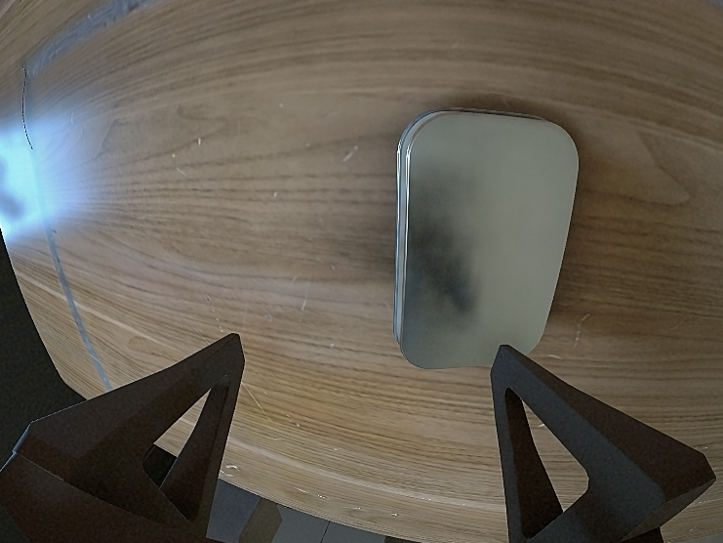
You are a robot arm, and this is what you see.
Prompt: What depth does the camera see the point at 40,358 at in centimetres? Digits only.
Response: 113.0

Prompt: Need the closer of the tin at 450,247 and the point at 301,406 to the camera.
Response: tin at 450,247

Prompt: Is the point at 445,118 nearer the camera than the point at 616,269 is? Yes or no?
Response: Yes

